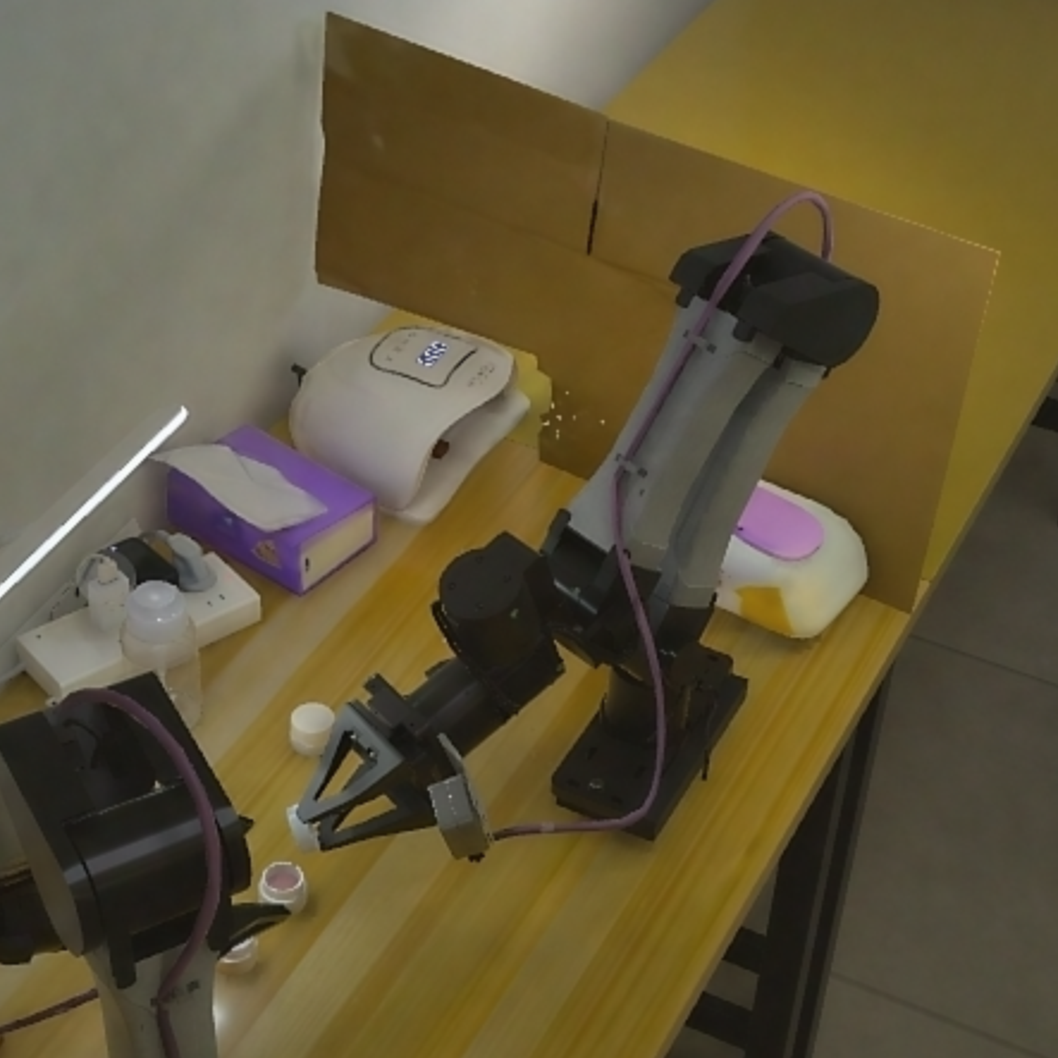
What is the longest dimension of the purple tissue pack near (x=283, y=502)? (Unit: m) Around 0.18 m, longest side.
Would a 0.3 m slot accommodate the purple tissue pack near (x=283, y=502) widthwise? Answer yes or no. yes
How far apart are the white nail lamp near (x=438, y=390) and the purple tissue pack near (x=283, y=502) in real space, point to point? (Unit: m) Straight line: 0.18 m.
